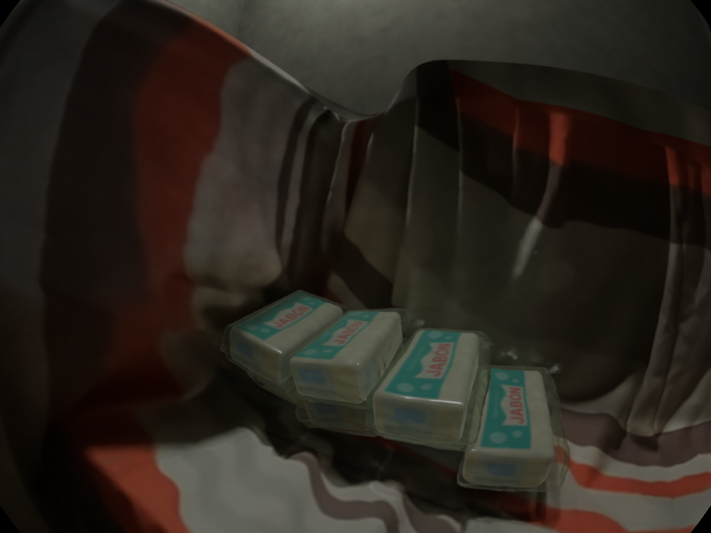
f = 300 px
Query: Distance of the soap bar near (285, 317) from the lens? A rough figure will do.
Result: 24 centimeters
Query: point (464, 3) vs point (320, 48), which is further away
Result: point (320, 48)
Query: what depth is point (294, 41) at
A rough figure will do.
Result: 106 centimeters
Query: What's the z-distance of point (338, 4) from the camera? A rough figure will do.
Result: 94 centimeters
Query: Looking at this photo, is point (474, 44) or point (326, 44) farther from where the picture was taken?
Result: point (326, 44)
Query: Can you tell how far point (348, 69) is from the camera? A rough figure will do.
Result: 98 centimeters
